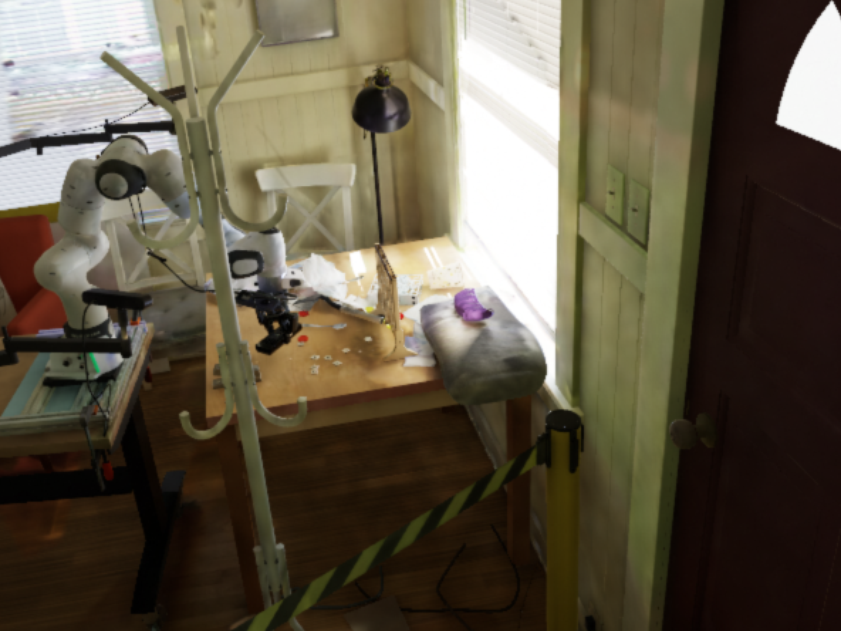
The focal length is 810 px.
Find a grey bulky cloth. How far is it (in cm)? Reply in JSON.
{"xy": [489, 358], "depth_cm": 210.4}
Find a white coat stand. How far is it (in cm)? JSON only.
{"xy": [264, 552], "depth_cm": 197.2}
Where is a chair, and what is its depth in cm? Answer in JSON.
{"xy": [335, 178], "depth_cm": 339.4}
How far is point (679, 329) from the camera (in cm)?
145.8
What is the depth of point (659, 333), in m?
1.515
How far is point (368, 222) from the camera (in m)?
3.713
